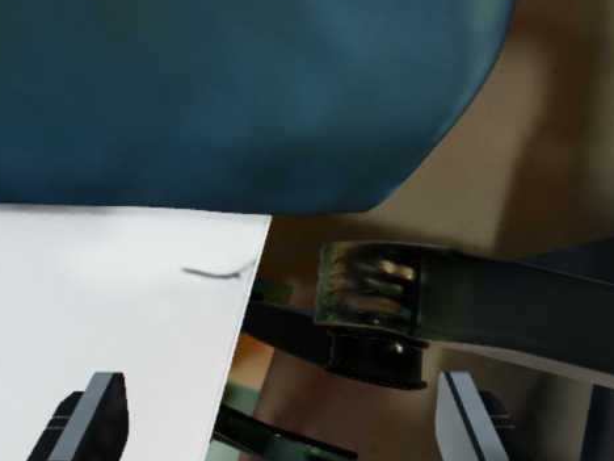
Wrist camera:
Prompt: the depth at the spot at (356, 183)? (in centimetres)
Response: Roughly 26.0 cm

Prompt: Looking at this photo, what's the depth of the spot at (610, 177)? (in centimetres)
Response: Roughly 129.9 cm

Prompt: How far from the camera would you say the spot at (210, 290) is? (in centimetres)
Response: Roughly 32.2 cm

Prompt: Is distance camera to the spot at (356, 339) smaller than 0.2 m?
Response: No

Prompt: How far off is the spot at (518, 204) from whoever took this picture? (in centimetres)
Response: Roughly 123.5 cm

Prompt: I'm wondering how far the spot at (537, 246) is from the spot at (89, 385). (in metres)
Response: Roughly 1.181 m

